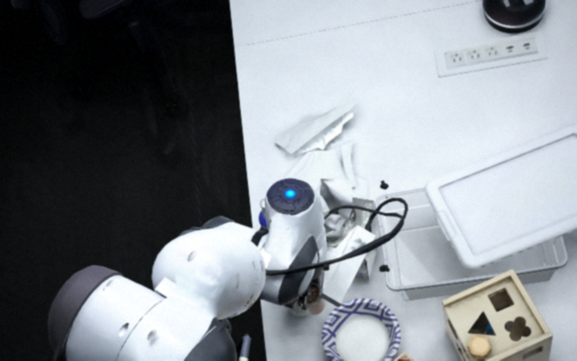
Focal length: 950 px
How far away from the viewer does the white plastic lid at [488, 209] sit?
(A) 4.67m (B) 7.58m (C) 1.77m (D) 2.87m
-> C
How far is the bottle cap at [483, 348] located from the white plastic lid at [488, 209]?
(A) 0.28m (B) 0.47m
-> A
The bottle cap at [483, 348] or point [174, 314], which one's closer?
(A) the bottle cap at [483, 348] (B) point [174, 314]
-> B
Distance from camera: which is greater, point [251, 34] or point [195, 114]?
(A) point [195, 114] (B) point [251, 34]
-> A
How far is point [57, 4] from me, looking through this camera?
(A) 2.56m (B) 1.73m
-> A
